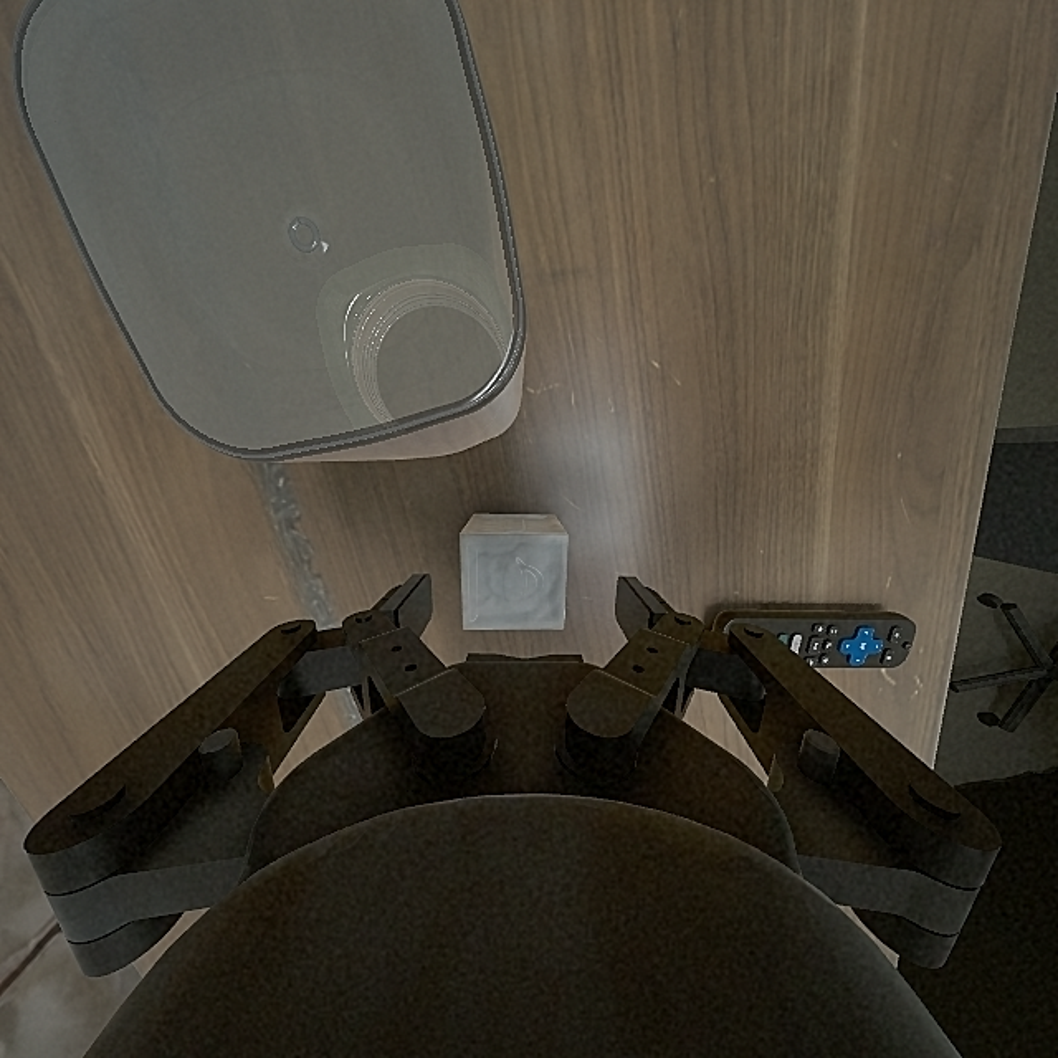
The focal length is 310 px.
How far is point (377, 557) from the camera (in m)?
0.210
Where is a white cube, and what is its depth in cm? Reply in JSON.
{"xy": [529, 559], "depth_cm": 15.9}
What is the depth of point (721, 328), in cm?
18.7
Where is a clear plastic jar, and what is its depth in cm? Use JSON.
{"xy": [222, 144], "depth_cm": 6.1}
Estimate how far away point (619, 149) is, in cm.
16.5
